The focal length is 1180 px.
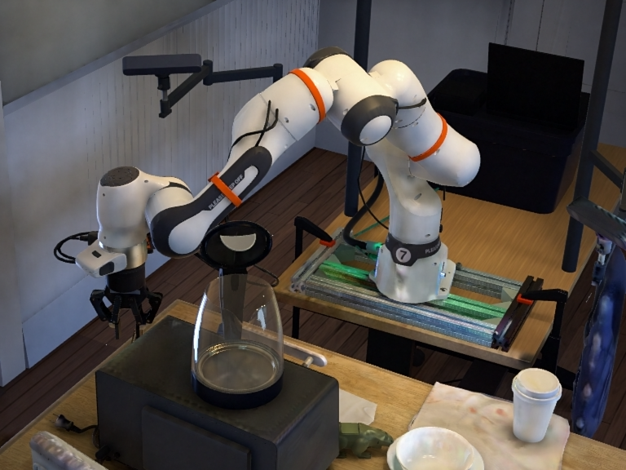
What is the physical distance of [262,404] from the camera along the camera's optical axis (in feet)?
6.265

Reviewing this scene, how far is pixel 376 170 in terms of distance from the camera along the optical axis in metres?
3.285

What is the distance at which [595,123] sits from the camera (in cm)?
262.2

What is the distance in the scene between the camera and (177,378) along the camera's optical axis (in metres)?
1.966

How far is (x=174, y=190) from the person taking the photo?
2124 millimetres

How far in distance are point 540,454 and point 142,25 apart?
2298 millimetres

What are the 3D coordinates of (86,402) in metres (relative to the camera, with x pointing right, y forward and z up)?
(-0.427, 2.225, -0.316)

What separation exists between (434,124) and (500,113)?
734mm

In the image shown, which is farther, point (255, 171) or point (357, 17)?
point (357, 17)

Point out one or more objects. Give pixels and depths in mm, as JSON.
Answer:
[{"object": "white paper cup", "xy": [535, 415], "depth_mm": 2137}, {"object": "kettle", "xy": [240, 318], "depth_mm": 1989}, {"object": "black power cord", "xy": [68, 423], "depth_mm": 2142}]

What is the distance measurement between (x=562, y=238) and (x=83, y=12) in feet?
5.371

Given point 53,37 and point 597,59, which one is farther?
point 53,37

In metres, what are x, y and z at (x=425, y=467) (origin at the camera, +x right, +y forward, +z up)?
(0.201, 2.098, -0.413)

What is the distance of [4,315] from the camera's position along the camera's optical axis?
363.6cm

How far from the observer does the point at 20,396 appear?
3.698 meters

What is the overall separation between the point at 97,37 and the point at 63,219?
592 millimetres

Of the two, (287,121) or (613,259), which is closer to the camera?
(287,121)

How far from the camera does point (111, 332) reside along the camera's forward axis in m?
4.030
